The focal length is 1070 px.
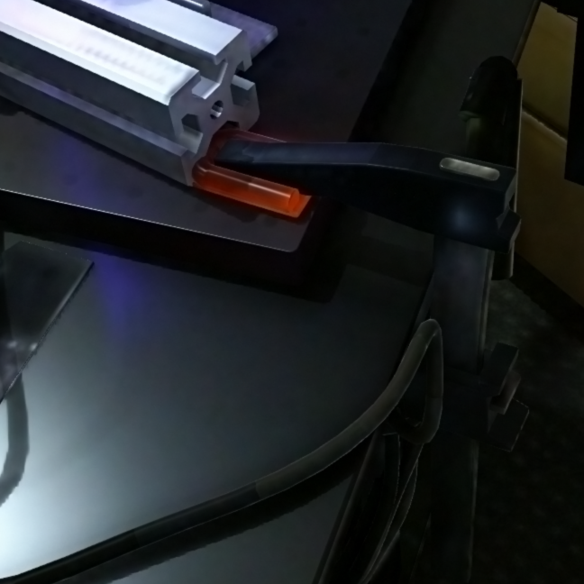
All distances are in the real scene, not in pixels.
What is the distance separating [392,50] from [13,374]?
0.19 m

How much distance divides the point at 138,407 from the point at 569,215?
78.0 cm

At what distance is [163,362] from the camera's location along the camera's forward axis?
1.144 ft

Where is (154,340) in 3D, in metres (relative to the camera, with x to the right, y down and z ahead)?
(-0.045, 0.016, 0.355)

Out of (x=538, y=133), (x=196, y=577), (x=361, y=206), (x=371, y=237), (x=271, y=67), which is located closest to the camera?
(x=196, y=577)

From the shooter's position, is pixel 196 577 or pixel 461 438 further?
pixel 461 438

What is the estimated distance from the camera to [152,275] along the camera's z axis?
0.37 meters

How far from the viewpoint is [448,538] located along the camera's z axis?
1.603 feet

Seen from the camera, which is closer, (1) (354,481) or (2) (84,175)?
(1) (354,481)

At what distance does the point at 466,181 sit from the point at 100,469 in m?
0.14

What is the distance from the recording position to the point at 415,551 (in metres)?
1.01

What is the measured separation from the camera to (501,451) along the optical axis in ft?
3.76

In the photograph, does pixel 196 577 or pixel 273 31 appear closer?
pixel 196 577

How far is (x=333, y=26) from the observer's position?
1.367ft

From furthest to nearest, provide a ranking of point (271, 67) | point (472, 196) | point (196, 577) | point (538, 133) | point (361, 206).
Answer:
point (538, 133)
point (271, 67)
point (361, 206)
point (472, 196)
point (196, 577)

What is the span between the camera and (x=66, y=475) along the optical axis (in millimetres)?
326

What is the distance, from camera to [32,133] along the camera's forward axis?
1.301 ft

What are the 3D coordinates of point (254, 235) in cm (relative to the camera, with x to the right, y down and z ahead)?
(-1.2, -1.9, 35.5)

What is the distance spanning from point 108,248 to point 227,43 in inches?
3.33

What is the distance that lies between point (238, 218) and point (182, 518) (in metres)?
0.11

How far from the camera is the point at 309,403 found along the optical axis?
0.33 m

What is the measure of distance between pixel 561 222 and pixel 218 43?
30.05 inches

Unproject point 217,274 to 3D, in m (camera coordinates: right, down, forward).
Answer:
(-0.026, -0.006, 0.370)
